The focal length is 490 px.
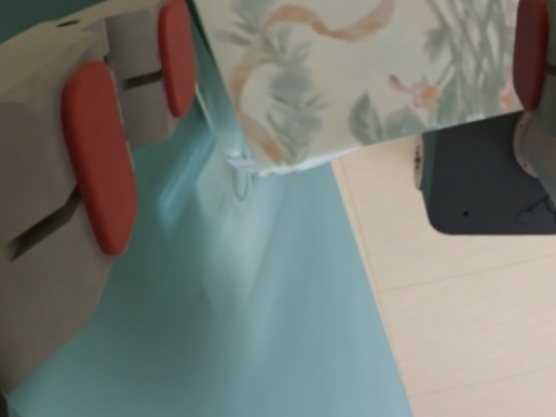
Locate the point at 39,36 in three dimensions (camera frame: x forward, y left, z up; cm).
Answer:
(8.5, 4.8, 3.2)

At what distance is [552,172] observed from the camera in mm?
694

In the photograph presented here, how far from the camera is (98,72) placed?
0.240ft

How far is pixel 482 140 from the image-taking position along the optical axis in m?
0.853

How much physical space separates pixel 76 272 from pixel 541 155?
0.828 meters

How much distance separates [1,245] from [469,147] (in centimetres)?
90.8

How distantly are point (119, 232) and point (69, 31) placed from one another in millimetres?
40

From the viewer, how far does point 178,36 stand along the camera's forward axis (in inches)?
4.87

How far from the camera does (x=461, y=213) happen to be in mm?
950

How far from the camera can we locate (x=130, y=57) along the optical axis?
0.356ft

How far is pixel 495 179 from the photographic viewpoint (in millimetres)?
896

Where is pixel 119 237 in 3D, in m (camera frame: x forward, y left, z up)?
(0.079, 0.027, -0.005)

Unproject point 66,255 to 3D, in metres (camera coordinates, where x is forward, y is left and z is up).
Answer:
(0.066, 0.031, -0.007)

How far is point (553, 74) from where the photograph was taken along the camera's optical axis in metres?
0.100

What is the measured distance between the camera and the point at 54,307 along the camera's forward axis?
66 millimetres

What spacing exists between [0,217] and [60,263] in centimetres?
1.3

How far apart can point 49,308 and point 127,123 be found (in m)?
0.062
